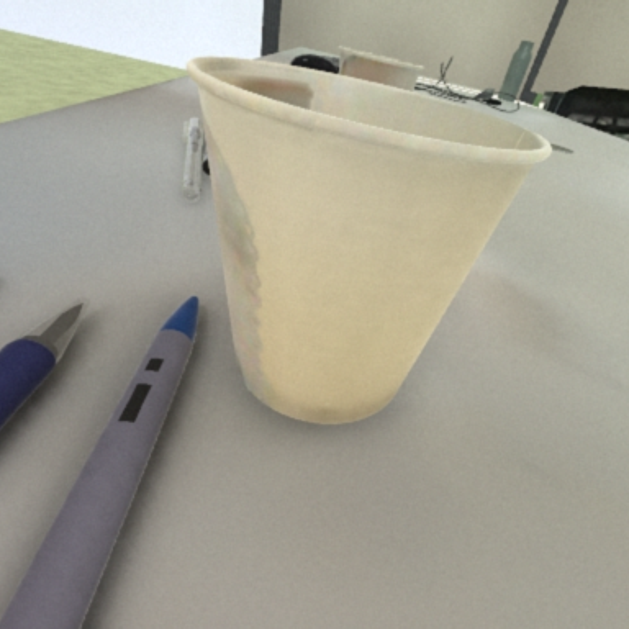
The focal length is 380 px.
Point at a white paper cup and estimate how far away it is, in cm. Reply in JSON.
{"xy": [334, 218], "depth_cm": 5.7}
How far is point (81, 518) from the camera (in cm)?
6.0
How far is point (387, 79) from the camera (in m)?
0.28
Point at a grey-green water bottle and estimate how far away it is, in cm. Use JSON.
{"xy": [510, 82], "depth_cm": 146.6}
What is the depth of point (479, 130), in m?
0.09
